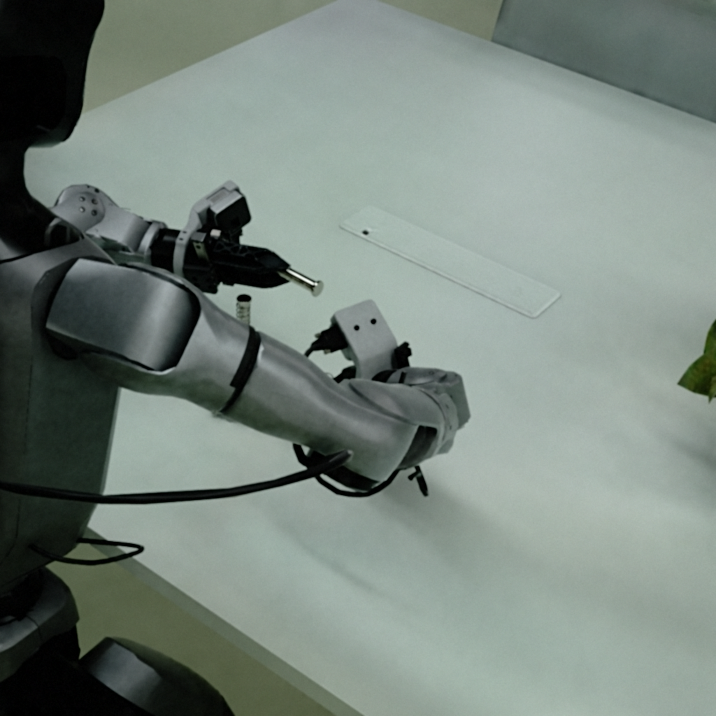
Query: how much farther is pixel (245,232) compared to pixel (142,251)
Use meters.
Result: 0.31 m
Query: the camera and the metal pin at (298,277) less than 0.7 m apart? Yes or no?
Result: No
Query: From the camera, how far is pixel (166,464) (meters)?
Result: 1.20 m
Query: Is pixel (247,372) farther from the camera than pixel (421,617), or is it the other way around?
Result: Pixel (421,617)
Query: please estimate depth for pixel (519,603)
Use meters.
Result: 1.10 m
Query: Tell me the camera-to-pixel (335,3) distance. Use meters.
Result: 2.12 m
